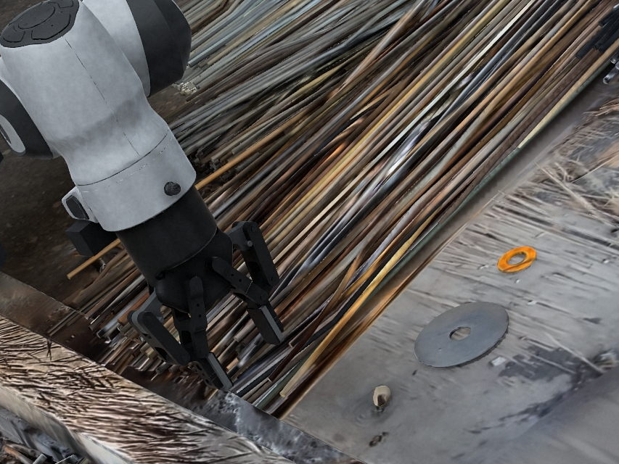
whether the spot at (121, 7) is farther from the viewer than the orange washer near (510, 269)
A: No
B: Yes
A
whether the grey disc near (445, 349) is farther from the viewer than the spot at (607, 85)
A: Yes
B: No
B
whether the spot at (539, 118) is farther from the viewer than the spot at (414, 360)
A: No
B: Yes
B
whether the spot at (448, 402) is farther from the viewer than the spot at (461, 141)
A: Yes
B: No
B
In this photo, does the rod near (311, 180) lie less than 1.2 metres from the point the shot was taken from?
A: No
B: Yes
A
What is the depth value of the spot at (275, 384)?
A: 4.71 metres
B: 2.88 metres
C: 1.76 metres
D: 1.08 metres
C
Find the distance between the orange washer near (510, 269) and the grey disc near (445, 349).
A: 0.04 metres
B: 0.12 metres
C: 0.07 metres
B
